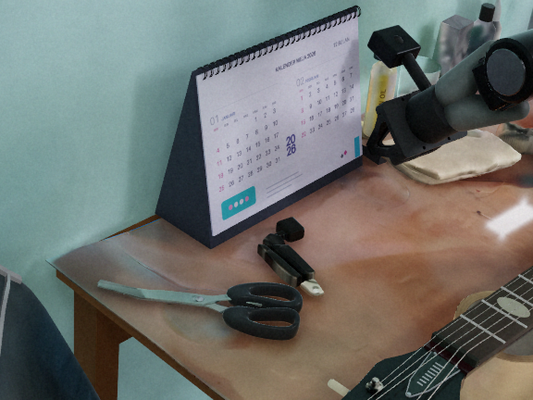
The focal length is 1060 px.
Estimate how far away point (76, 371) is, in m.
0.86
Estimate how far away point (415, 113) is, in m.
1.12
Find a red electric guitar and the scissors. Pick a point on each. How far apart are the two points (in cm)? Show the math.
Red electric guitar: pixel (502, 310), depth: about 87.5 cm
Scissors: pixel (266, 307), depth: about 99.0 cm
Offset in the image plane: about 19.3 cm
Depth offset = 99.0 - 87.5 = 11.5 cm
Total distance = sqrt(offset in the image plane^2 + depth offset^2) = sqrt(19.3^2 + 11.5^2) = 22.5 cm
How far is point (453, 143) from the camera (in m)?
1.27
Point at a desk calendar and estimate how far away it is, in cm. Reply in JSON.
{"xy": [226, 148], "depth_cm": 104.5}
